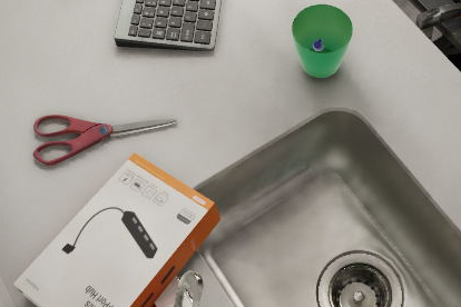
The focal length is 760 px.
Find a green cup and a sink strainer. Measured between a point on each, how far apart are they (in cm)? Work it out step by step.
Green cup: at (313, 22), depth: about 101.1 cm
Sink strainer: at (364, 285), depth: about 105.0 cm
Difference in the image plane: about 36.7 cm
Depth difference = 105.0 - 101.1 = 3.9 cm
Total distance = sqrt(difference in the image plane^2 + depth difference^2) = sqrt(36.7^2 + 3.9^2) = 36.9 cm
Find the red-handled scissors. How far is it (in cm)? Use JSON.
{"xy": [96, 132], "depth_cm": 95.5}
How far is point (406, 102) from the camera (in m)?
1.002
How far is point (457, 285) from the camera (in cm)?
100.1
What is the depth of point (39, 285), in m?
0.812
